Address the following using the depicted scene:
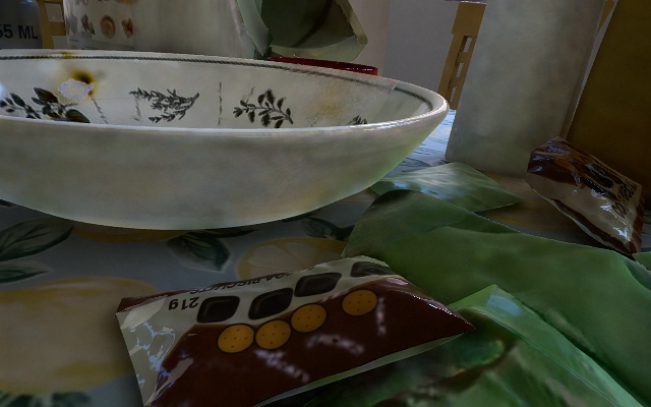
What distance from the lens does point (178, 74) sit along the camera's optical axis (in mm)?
450

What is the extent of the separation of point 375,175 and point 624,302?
0.122m

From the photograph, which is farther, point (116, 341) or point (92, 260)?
point (92, 260)

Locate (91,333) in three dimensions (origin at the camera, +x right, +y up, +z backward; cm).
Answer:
(-8.2, -4.6, -17.1)

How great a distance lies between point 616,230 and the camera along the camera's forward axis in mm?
273

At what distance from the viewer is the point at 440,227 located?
222mm

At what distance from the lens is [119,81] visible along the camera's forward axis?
42.3 cm

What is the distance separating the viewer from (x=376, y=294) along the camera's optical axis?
14.1 cm

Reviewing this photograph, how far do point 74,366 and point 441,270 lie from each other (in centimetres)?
13.3

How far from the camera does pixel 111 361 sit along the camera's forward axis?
15.7cm

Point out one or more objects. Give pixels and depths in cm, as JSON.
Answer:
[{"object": "large white patterned bowl", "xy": [72, 120], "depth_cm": 37.6}, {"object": "brown snack packet", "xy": [342, 322], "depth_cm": 13.7}]

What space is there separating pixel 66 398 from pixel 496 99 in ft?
1.216

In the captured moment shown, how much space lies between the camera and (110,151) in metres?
0.165

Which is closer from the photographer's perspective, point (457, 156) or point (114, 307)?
point (114, 307)

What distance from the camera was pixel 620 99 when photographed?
0.362 m

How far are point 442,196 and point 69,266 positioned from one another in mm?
216

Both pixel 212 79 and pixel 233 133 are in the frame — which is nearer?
pixel 233 133

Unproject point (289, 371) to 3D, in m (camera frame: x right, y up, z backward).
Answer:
(-0.010, -0.046, -0.133)
